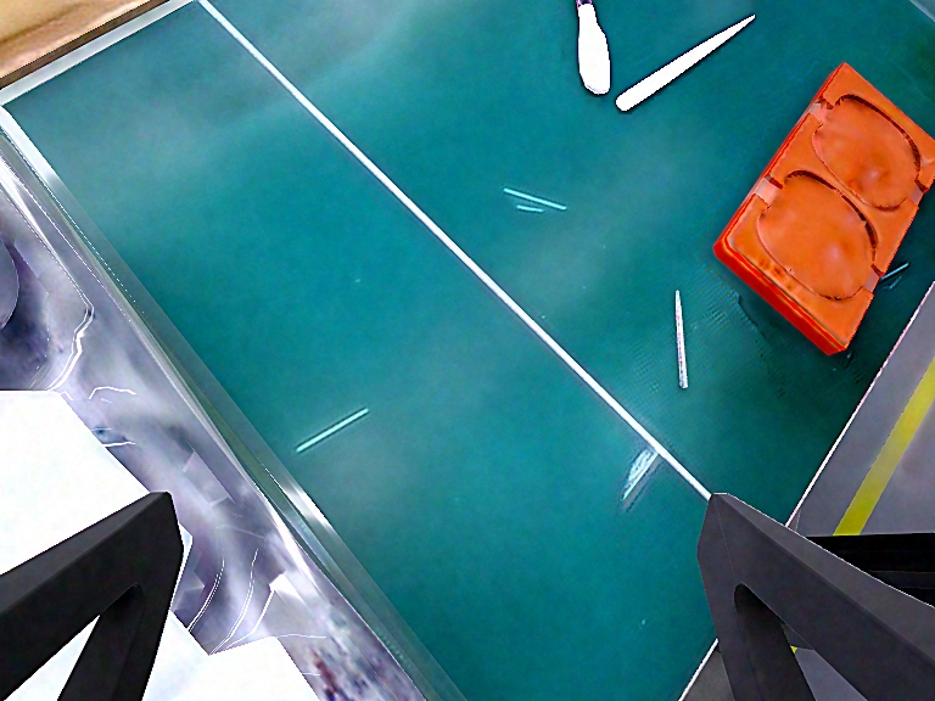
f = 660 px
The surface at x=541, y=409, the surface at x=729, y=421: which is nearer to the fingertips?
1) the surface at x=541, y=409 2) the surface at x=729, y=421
1)
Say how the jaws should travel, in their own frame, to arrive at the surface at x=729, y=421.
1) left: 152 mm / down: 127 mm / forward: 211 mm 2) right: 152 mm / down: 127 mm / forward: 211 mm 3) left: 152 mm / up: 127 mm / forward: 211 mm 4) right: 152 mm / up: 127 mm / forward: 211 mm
2)
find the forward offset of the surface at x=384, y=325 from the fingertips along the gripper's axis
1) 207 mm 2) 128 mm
1)
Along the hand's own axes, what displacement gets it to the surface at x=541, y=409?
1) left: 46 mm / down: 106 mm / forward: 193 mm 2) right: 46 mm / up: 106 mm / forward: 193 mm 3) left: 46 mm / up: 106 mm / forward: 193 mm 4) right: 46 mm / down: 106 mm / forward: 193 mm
4)
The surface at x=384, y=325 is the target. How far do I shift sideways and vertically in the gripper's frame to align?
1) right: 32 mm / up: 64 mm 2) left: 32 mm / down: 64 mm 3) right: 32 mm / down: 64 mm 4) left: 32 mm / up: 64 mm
2)
